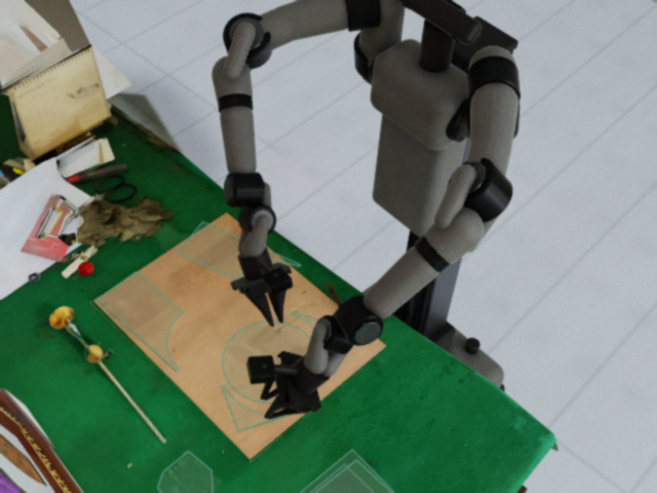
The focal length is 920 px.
1. Need the closer of the beige calendar seen at x=73, y=110 and the brown plywood board seen at x=204, y=340 to the camera. Answer in a sentence.
Checking the beige calendar seen at x=73, y=110 against the brown plywood board seen at x=204, y=340, the one with less depth is the brown plywood board.
2. The spot at x=301, y=409 is how far from the camera? Answer in a sentence.
The spot at x=301, y=409 sits 5 ft from the camera.
3. Taking the spot at x=512, y=80 as the closer one, how much farther is the brown rag seen at x=113, y=221? Answer in a sentence.
Measured from the camera, the brown rag seen at x=113, y=221 sits behind the spot at x=512, y=80 by 1 ft.
4. Length of the straight line joining the beige calendar seen at x=73, y=110 and the spot at x=301, y=409? Answer in a sentence.
The vector from the beige calendar seen at x=73, y=110 to the spot at x=301, y=409 has a length of 3 ft.
5. For the spot at x=76, y=93 and the spot at x=501, y=192, how much farther from the camera is the first? Answer in a sentence.
The depth offset of the spot at x=76, y=93 relative to the spot at x=501, y=192 is 2 ft.
